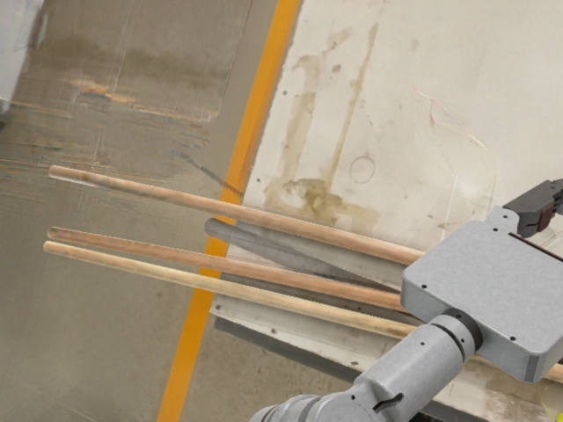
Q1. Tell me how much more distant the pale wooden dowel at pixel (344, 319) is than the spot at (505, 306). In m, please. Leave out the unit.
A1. 0.353

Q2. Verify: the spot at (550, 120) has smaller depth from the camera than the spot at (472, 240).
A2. no

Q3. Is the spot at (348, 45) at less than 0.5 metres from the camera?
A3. no

